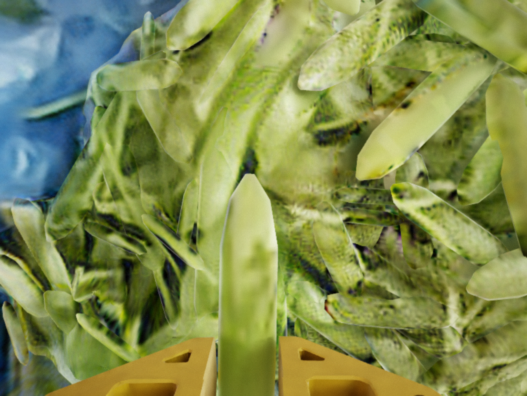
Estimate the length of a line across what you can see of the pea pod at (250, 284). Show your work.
Real span ≈ 1.3 cm
Endpoints: (218, 284), (277, 285)
Span in the image = sqrt((277 - 218)^2 + (285 - 284)^2) = 59 px
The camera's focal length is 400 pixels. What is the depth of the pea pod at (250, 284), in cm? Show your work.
Depth = focal length * real span / span in the image = 400 * 1.3 / 59 = 8.8 cm
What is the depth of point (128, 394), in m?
0.069
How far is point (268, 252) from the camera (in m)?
0.087
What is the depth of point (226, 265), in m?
0.088
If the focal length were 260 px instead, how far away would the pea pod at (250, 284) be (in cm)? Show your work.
Depth = focal length * real span / span in the image = 260 * 1.3 / 59 = 5.7 cm
